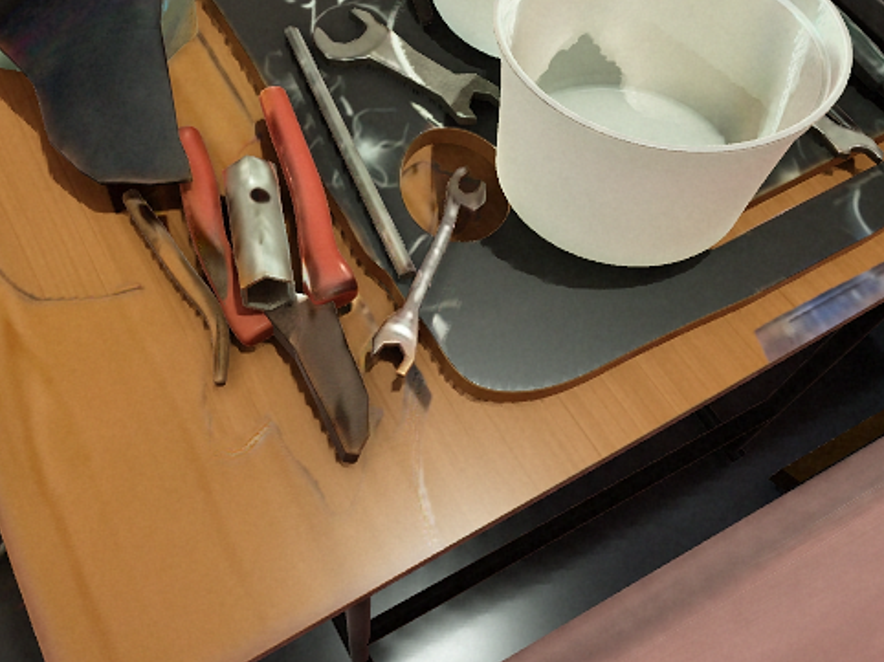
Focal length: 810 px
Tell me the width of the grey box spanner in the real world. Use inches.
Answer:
1.1
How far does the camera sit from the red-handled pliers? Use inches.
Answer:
15.8
